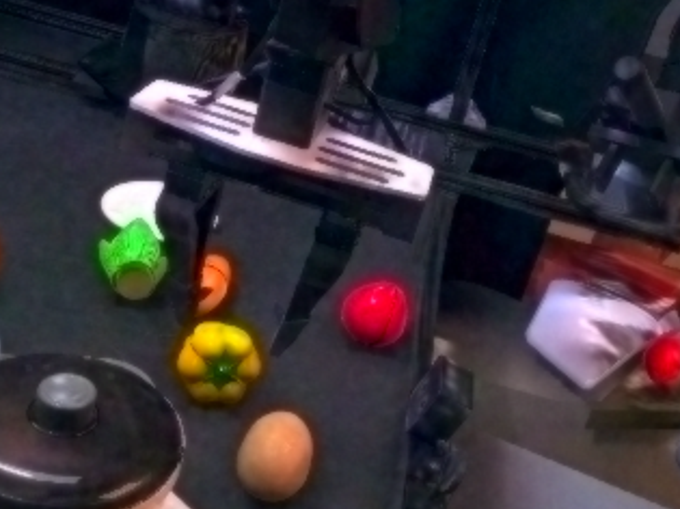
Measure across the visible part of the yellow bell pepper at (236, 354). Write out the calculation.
Real size ≈ 5.1 cm
Opposite edges: (197, 325), (258, 370)
Apparent size = √((258 − 197)² + (370 − 325)²) = 76 px
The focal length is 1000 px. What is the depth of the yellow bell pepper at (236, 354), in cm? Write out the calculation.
Distance from the camera = focal length × real size / apparent size = 1000 × 5.1 / 76 = 67.1 cm
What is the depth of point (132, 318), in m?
0.72
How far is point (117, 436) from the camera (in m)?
0.46
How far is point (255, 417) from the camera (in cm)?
65.4
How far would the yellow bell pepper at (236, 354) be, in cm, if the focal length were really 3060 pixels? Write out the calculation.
Distance from the camera = focal length × real size / apparent size = 3060 × 5.1 / 76 = 205.3 cm
